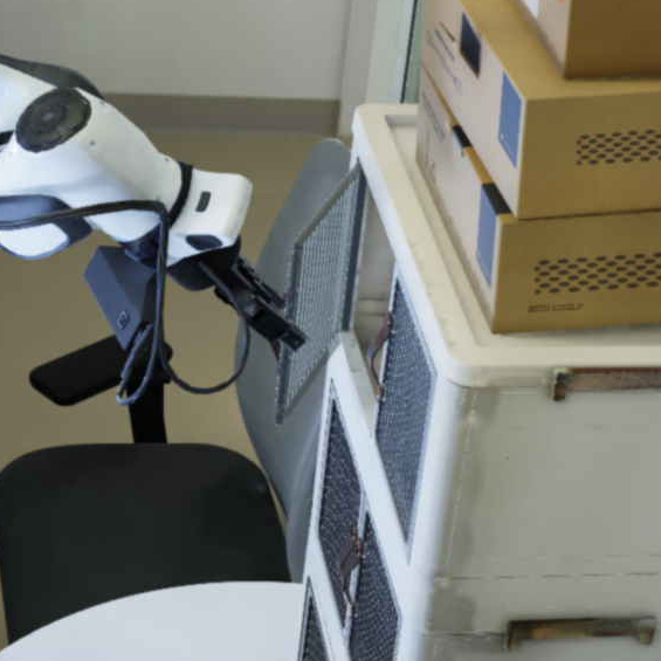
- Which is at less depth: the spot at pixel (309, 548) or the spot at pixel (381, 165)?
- the spot at pixel (381, 165)
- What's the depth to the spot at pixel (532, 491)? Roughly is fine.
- 182 cm
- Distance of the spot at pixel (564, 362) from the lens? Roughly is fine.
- 176 cm
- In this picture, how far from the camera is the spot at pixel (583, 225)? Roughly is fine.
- 176 cm
